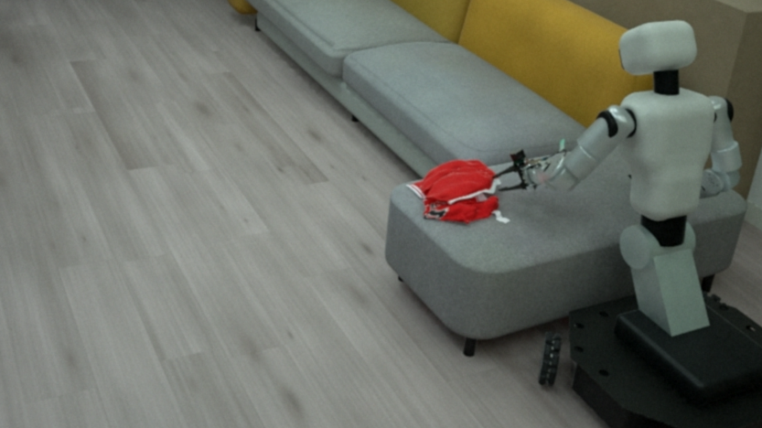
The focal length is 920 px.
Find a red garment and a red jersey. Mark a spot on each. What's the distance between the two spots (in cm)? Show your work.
Red garment: pixel (455, 184), depth ~ 276.5 cm
Red jersey: pixel (447, 212), depth ~ 269.7 cm
Gap across the image ~ 8.5 cm
Depth gap = 276.5 - 269.7 = 6.8 cm
Total distance = sqrt(gap across the image**2 + depth gap**2) = sqrt(8.5**2 + 6.8**2) = 10.9 cm
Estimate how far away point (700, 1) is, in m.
3.377
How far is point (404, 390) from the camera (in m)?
2.549
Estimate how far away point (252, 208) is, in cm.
337.4
